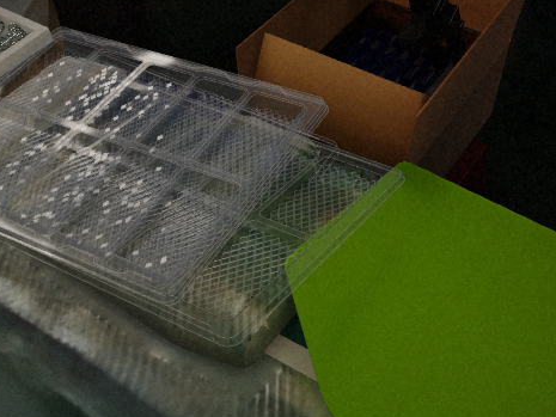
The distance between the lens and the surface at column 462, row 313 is 87.9 cm.
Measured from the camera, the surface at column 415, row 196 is 102.5 cm away.
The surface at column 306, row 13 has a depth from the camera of 142.3 cm.
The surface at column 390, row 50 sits 166.1 cm from the camera.
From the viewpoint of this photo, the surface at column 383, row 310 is 87.8 cm away.
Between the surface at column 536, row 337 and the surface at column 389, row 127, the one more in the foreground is the surface at column 536, row 337.
